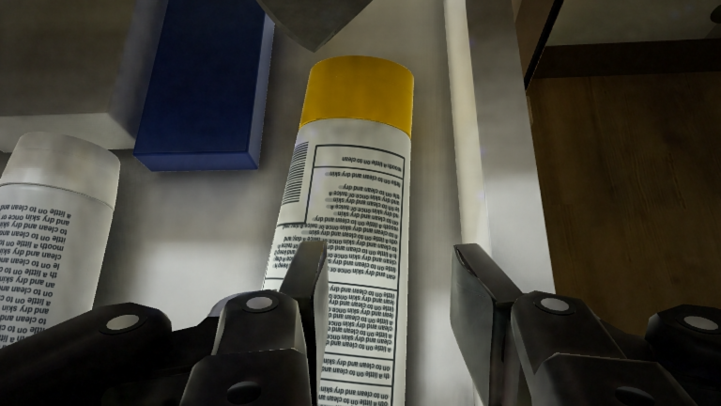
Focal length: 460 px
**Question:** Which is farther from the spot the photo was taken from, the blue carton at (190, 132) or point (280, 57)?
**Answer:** point (280, 57)

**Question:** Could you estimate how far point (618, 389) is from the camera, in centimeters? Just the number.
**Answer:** 4.2

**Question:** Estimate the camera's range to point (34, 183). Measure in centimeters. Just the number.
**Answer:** 16.0

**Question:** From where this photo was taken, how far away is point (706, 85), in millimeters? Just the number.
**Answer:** 1009

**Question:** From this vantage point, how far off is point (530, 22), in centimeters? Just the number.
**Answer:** 20.7

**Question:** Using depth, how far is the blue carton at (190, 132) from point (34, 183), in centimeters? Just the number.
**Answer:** 5.7

